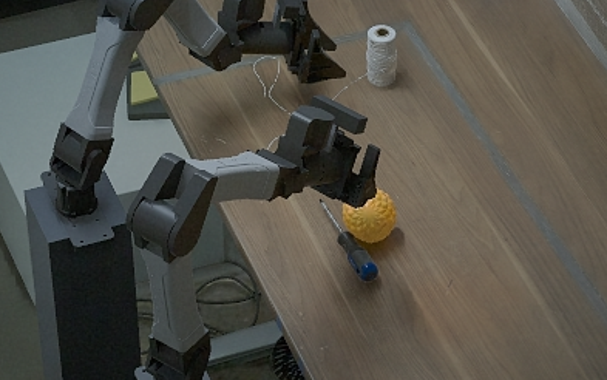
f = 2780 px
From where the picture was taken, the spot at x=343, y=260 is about 14.6 ft away.
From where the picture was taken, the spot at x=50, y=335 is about 15.4 ft away.
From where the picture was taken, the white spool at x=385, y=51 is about 15.5 ft away.
